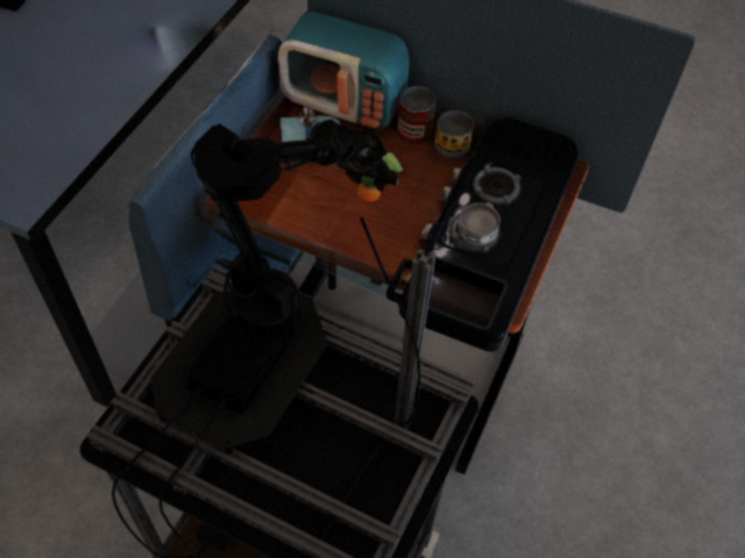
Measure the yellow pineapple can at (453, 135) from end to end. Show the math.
True size ≈ 8.7 cm
Opposite edges: (451, 157), (456, 110)
Size in the image = √((456 - 451)² + (157 - 110)²) = 47 px
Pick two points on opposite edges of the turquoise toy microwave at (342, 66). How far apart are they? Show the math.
True size ≈ 17.6 cm
Opposite edges: (329, 114), (355, 23)
Size in the image = √((355 - 329)² + (114 - 23)²) = 95 px
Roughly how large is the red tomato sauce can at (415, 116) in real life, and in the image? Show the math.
True size ≈ 10.3 cm
Opposite edges: (414, 142), (418, 86)
Size in the image = √((418 - 414)² + (142 - 86)²) = 56 px
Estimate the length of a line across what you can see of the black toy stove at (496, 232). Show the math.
True size ≈ 17.9 cm
Opposite edges: (442, 210), (541, 250)
Size in the image = √((541 - 442)² + (250 - 210)²) = 107 px
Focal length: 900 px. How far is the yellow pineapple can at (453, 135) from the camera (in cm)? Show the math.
Depth = focal length × true size / size in the image = 900 × 8.7 / 47 = 166.6 cm
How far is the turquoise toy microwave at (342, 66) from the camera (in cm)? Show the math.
Depth = focal length × true size / size in the image = 900 × 17.6 / 95 = 166.7 cm
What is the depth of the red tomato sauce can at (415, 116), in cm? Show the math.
Depth = focal length × true size / size in the image = 900 × 10.3 / 56 = 165.5 cm
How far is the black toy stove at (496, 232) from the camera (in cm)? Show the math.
Depth = focal length × true size / size in the image = 900 × 17.9 / 107 = 150.6 cm
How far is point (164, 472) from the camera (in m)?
1.252
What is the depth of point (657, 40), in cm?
141.7
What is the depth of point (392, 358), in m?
1.368
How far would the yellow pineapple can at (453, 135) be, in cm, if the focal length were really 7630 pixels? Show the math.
Depth = focal length × true size / size in the image = 7630 × 8.7 / 47 = 1412.4 cm
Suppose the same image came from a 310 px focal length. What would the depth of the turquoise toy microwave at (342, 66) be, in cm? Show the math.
Depth = focal length × true size / size in the image = 310 × 17.6 / 95 = 57.4 cm
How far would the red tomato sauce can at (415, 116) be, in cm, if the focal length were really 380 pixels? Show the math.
Depth = focal length × true size / size in the image = 380 × 10.3 / 56 = 69.9 cm
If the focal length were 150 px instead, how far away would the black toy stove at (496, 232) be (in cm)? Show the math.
Depth = focal length × true size / size in the image = 150 × 17.9 / 107 = 25.1 cm
